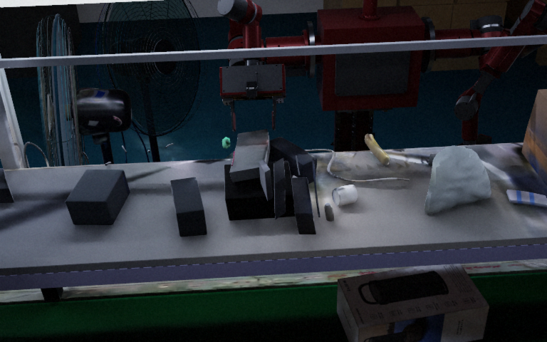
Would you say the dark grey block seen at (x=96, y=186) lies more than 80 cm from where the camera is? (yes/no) yes
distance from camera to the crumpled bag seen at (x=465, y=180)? 144 cm
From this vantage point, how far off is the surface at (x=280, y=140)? 166 cm
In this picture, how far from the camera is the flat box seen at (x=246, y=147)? 158 cm
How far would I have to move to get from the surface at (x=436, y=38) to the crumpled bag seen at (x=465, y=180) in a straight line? 75 cm
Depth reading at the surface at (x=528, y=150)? 166 cm
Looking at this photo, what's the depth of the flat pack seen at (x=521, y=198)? 151 cm
